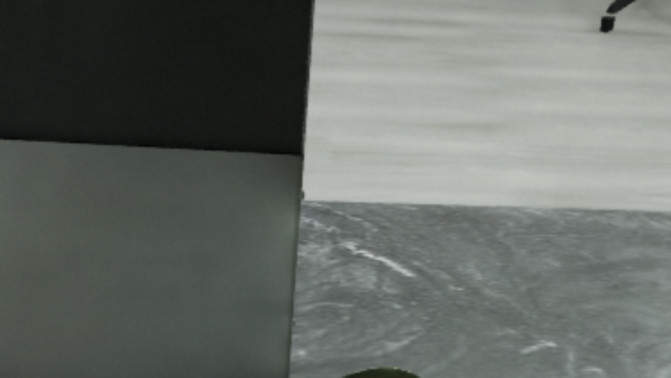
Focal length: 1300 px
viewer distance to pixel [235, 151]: 77.1 centimetres
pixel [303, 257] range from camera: 129.2 centimetres
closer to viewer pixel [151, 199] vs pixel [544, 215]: Pixel [151, 199]
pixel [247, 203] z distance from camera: 78.8 centimetres
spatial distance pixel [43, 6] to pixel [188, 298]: 20.6 centimetres
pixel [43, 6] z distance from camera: 72.7 centimetres
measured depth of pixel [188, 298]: 82.2 centimetres
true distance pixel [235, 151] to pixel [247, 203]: 3.6 centimetres
